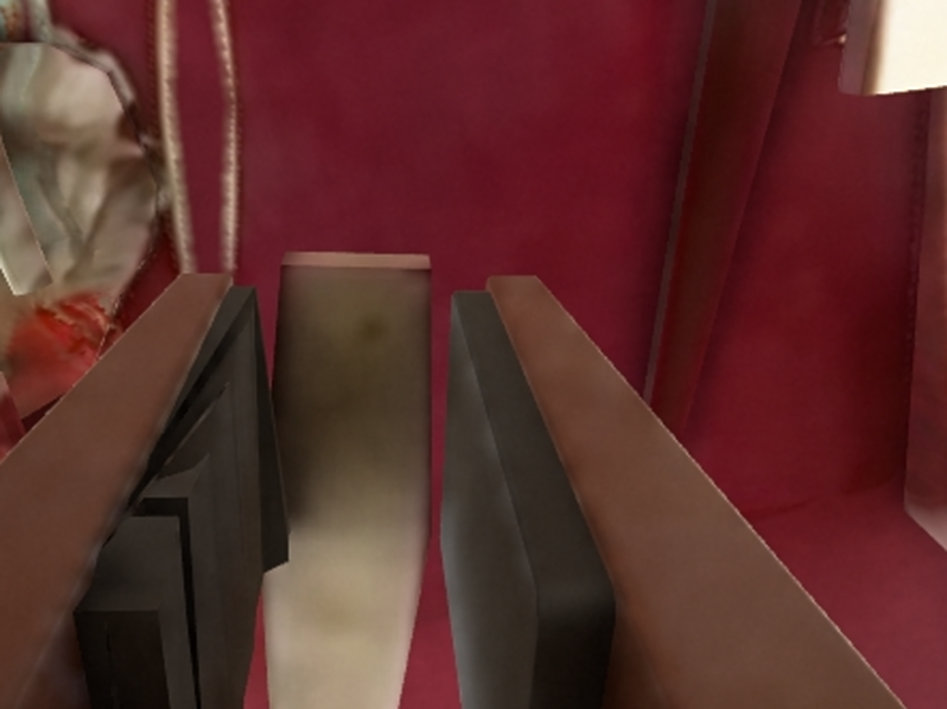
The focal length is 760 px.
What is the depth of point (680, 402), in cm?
19.6
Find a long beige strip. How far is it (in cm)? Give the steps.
Pixel: (338, 599)
Opposite edges: (263, 621), (412, 628)
Span in the image = sqrt((412 - 263)^2 + (628 - 621)^2) = 149 px
Actual span: about 1.5 cm
Depth = focal length * actual span / span in the image = 760 * 1.5 / 149 = 7.7 cm
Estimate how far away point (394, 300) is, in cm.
6.4
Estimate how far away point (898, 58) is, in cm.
12.8
